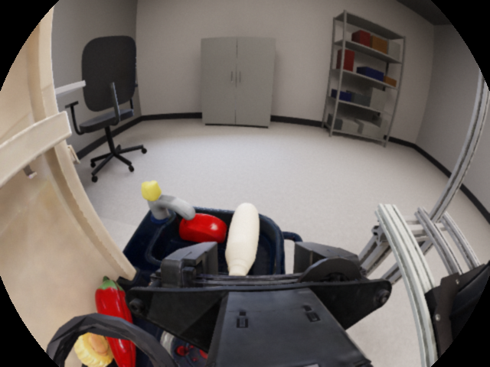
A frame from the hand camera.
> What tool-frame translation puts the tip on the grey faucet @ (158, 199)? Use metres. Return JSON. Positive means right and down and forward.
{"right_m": -0.106, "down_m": -0.041, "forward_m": 0.073}
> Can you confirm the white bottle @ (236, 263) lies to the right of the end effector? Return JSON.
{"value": false}
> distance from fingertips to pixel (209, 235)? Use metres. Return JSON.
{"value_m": 0.108}
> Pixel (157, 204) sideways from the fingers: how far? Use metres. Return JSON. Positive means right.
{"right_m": -0.108}
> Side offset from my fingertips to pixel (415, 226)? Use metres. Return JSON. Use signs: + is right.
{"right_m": 0.296}
